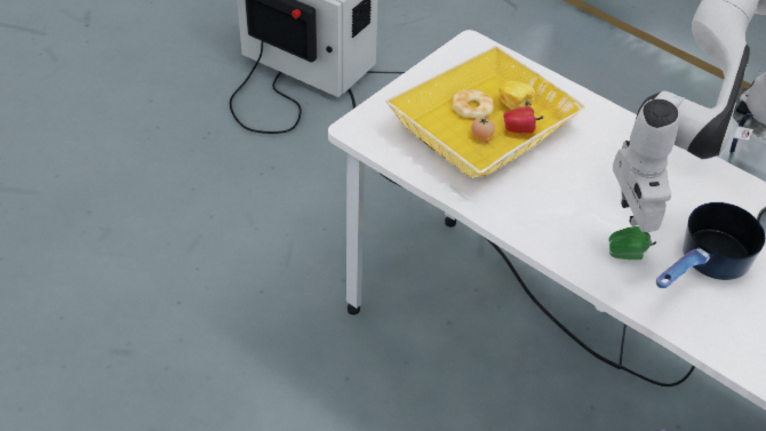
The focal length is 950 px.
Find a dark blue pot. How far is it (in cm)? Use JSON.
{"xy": [710, 237], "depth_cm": 221.0}
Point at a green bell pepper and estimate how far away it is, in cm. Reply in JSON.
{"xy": [620, 246], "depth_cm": 209.9}
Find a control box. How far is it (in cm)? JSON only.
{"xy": [325, 17], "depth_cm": 334.1}
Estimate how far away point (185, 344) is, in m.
2.767
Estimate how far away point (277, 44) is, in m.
3.490
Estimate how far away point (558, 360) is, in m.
2.843
